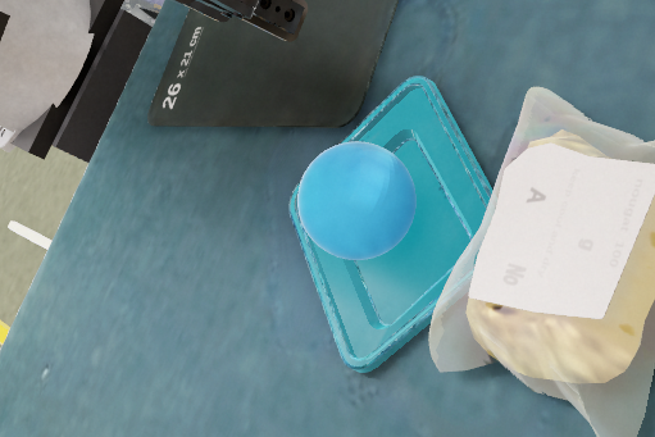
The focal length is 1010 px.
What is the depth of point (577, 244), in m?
0.43
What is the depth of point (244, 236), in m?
0.66
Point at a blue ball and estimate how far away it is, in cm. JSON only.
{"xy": [356, 189], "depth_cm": 50.8}
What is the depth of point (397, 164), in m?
0.52
